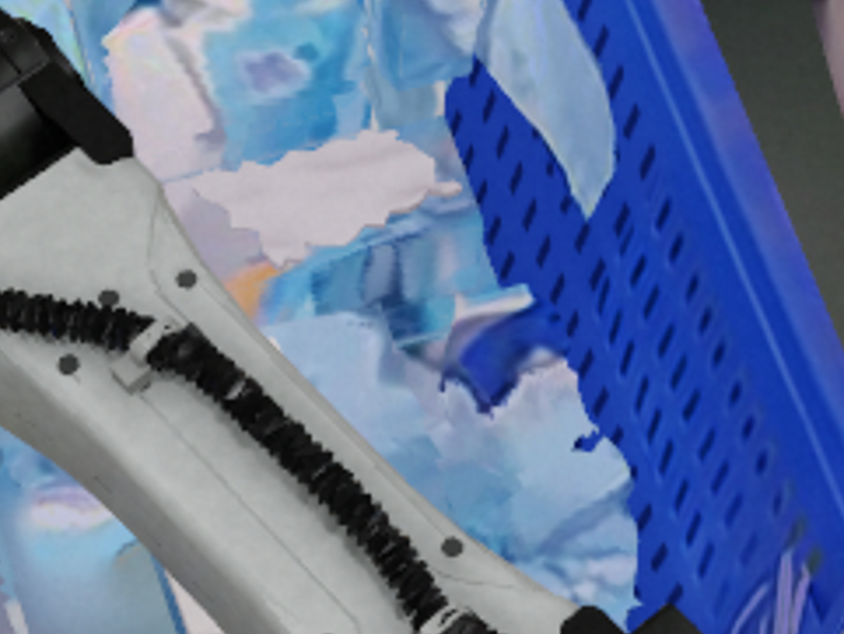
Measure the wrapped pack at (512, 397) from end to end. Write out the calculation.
True size ≈ 9.7 cm
Opposite edges: (480, 294), (533, 465)
Size in pixels = √((533 − 480)² + (465 − 294)²) = 179 px
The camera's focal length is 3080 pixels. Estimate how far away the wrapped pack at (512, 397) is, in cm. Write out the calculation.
Distance = focal length × true size ÷ size in pixels = 3080 × 9.7 ÷ 179 = 166.9 cm
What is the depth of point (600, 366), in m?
1.611
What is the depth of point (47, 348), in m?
0.700
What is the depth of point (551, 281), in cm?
165.1
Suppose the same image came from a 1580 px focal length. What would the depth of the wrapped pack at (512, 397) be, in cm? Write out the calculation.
Distance = focal length × true size ÷ size in pixels = 1580 × 9.7 ÷ 179 = 85.6 cm
